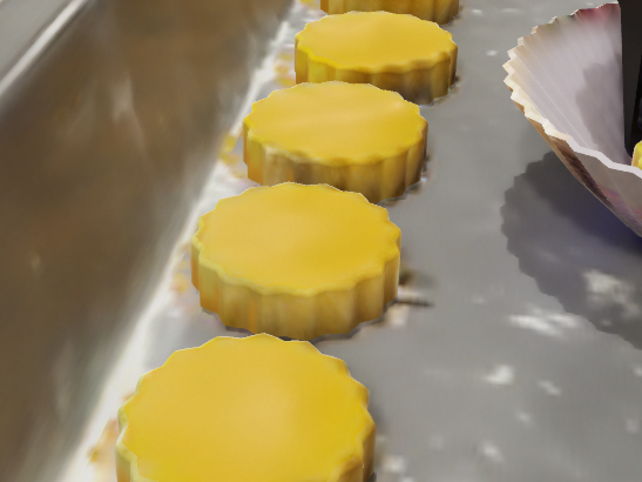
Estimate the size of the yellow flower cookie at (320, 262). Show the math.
Real size ≈ 3.5 cm
Edges: (190, 254), (398, 268)
Size in pixels = √((398 - 190)² + (268 - 254)²) = 208 px
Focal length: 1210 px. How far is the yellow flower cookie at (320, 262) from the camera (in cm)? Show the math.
Depth = focal length · real size / size in pixels = 1210 · 3.5 / 208 = 20.4 cm
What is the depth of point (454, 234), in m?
0.221
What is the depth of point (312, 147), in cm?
22.7
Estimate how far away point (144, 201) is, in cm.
20.5
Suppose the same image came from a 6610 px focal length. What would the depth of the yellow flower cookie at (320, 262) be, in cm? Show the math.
Depth = focal length · real size / size in pixels = 6610 · 3.5 / 208 = 111.2 cm
